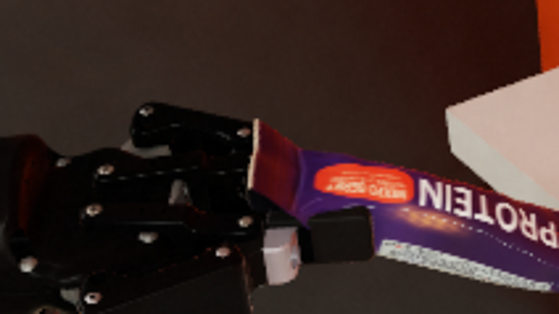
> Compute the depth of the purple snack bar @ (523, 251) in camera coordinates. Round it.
49 centimetres, roughly.
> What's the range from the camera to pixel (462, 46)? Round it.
93 centimetres from the camera.
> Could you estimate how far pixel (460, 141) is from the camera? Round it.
Estimated at 65 centimetres.
